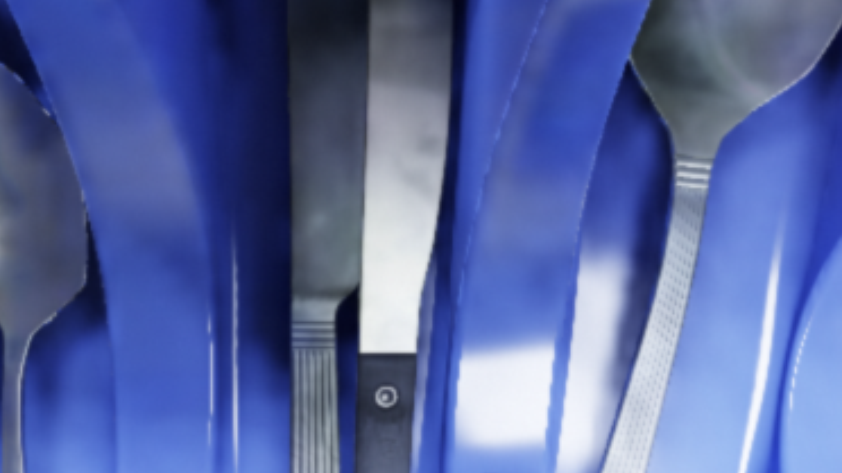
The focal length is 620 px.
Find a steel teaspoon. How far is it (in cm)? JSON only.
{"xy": [14, 177], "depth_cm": 11.4}
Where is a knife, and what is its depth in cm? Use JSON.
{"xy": [397, 123], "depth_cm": 11.0}
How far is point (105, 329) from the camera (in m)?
0.126
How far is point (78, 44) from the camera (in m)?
0.084
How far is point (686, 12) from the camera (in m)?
0.110
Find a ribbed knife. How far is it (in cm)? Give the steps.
Pixel: (333, 84)
Edges: (290, 272), (359, 272)
Size in pixels = 359 - 290 = 69 px
Physical size: about 1.3 cm
Distance from the camera = focal length * physical size / size in pixels = 620 * 1.3 / 69 = 11.7 cm
